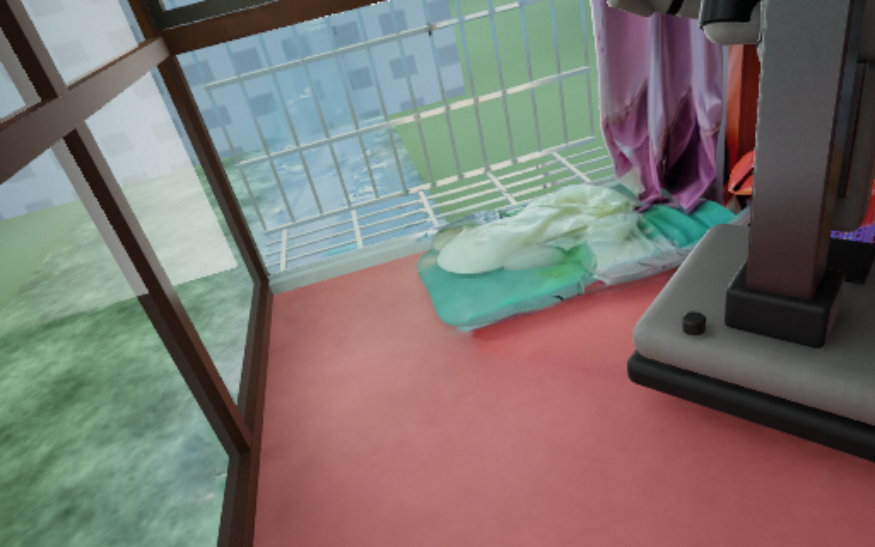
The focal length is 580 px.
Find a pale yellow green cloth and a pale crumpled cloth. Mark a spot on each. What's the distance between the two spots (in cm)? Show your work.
Pale yellow green cloth: at (556, 217), depth ≈ 176.8 cm
Pale crumpled cloth: at (622, 236), depth ≈ 165.7 cm
Offset in the image plane ≈ 17.9 cm
Depth offset = 176.8 - 165.7 = 11.1 cm
Distance = √(offset in the image plane² + depth offset²) = √(17.9² + 11.1²) = 21.1 cm
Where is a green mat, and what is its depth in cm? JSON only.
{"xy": [455, 301], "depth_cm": 165.6}
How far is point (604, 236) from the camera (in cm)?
166.5
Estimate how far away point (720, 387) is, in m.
1.074
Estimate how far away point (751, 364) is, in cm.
101.0
